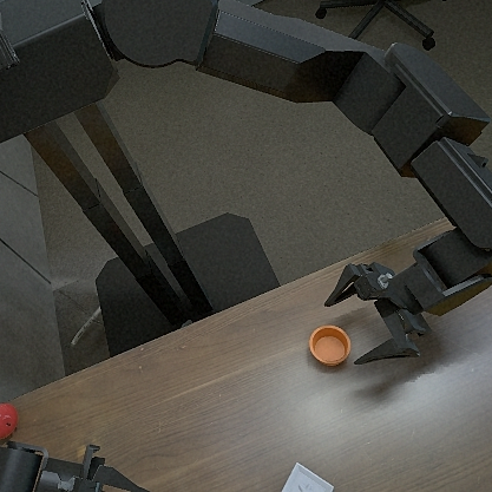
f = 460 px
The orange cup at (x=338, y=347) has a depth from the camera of 73.7 cm.
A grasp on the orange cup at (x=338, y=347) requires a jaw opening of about 6.0 cm.
